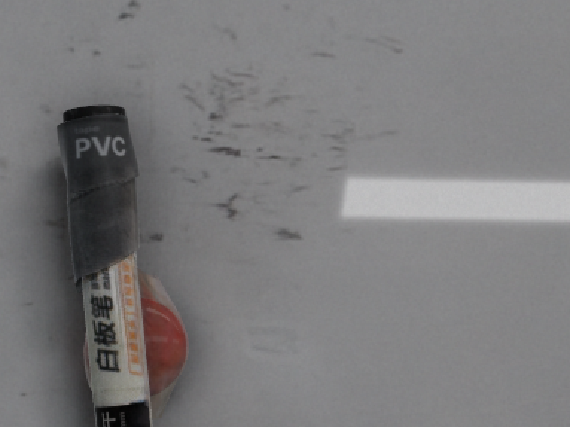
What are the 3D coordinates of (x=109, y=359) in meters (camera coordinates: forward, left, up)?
(0.297, 0.047, -0.039)

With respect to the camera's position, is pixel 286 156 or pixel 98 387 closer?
pixel 98 387

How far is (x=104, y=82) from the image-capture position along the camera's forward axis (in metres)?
0.33

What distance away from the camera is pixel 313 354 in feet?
1.07

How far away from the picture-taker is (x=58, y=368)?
1.062 ft

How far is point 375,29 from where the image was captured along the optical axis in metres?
0.33

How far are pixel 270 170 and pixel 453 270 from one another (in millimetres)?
61

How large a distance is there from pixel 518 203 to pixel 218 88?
3.71 inches

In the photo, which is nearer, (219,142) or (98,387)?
(98,387)

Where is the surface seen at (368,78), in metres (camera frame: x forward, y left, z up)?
(0.331, -0.024, 0.040)

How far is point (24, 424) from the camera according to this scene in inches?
12.69

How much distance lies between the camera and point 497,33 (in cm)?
33.3

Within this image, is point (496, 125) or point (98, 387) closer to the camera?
point (98, 387)

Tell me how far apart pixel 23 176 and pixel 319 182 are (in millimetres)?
86

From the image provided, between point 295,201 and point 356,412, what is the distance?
0.06m

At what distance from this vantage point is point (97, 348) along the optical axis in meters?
0.30

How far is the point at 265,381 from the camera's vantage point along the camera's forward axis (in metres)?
0.32
